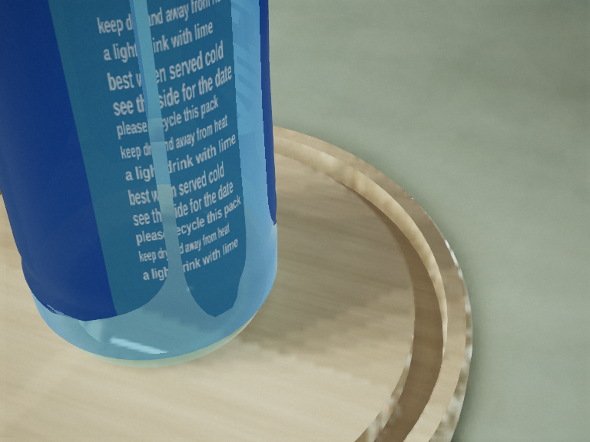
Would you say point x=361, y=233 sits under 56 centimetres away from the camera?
Yes.
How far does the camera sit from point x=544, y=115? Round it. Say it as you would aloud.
Thirty-four centimetres.
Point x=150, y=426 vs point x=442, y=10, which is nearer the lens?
Point x=150, y=426.
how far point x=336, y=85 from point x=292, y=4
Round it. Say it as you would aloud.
Six centimetres.
